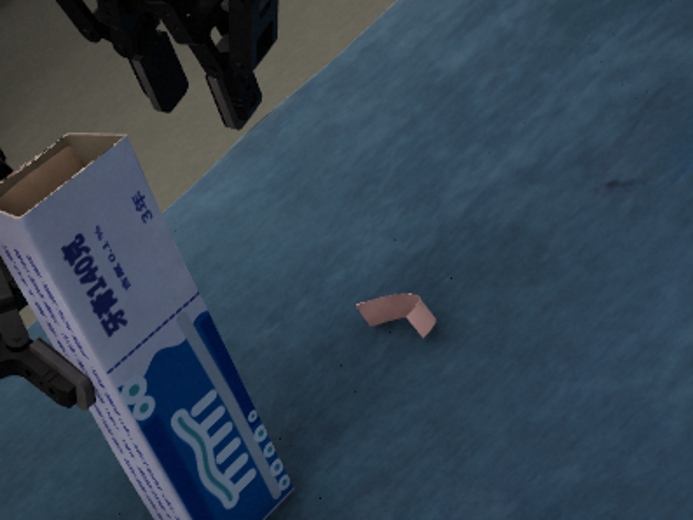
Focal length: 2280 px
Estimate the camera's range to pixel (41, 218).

~1.04 m.

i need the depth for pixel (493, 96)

~1.39 m.

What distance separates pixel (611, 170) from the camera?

~1.22 m.

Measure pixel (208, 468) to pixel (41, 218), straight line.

~0.16 m.

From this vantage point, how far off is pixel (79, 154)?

~1.08 m.

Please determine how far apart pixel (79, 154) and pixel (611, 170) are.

~0.30 m.

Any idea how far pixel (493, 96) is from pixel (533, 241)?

~0.20 m.

